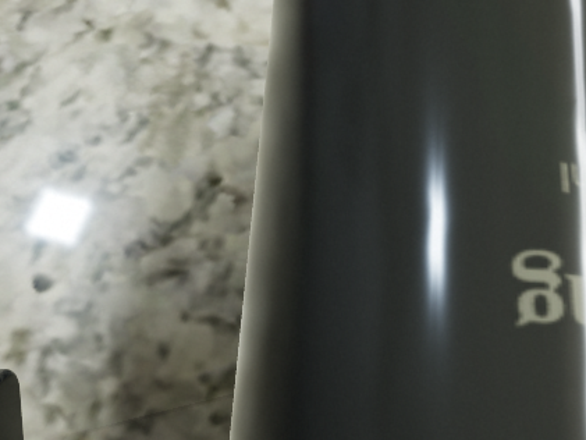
Operator: More than 10 cm between the camera and pixel [178, 159]?
Robot: yes
Operator: More than 8 cm between the camera and pixel [341, 255]?
Robot: yes
Operator: More than 5 cm between the camera and pixel [265, 429]?
Robot: yes
Operator: More than 5.8 cm between the camera and pixel [382, 132]?
Robot: yes
Operator: More than 4 cm between the camera and pixel [320, 433]?
Robot: yes
